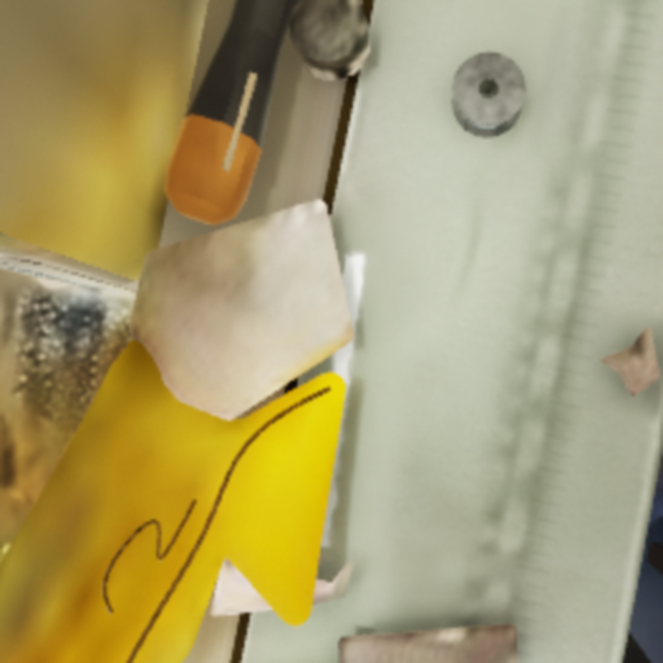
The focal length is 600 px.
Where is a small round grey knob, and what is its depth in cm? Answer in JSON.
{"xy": [323, 44], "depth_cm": 17.8}
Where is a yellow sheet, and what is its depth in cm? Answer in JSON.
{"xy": [74, 639], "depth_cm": 16.2}
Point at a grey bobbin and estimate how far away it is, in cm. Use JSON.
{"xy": [490, 114], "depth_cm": 17.7}
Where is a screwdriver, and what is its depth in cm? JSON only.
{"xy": [195, 167], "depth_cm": 17.0}
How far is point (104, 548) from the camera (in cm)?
16.8
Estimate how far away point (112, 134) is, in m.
0.154
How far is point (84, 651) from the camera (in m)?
0.162
